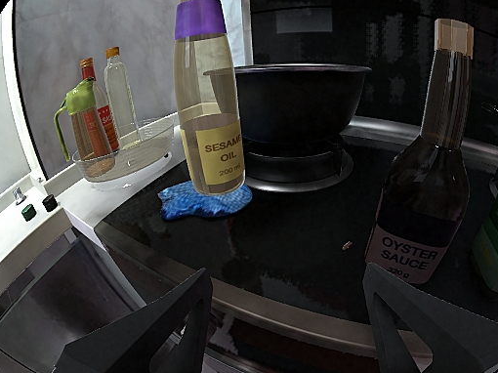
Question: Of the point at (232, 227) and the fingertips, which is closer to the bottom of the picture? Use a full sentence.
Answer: The fingertips are closer to the bottom edge than the point at (232, 227).

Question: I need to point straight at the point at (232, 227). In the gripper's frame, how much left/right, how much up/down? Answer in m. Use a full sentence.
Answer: To center the point at (232, 227) on the tool axis, the gripper moves 0.057m left and 0.059m down.

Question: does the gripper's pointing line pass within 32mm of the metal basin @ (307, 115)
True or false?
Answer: false

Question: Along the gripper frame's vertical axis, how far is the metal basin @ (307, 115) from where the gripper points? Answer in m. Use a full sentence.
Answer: The up/down move of the end effector in its own frame that lines it up with the metal basin @ (307, 115) is 0.057m up.

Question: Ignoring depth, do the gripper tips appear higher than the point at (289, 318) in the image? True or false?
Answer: True.

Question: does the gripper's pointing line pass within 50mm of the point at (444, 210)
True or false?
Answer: false

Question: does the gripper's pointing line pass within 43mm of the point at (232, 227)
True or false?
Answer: false

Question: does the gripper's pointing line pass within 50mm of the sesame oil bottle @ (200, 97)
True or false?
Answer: false

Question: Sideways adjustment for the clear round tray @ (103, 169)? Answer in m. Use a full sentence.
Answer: The side-to-side move that centers the gripper on the clear round tray @ (103, 169) is 0.301m left.

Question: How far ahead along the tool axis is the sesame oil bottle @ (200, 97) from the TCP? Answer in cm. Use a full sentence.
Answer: Along the tool axis, the sesame oil bottle @ (200, 97) sits beyond the tool tip by 7.9cm.

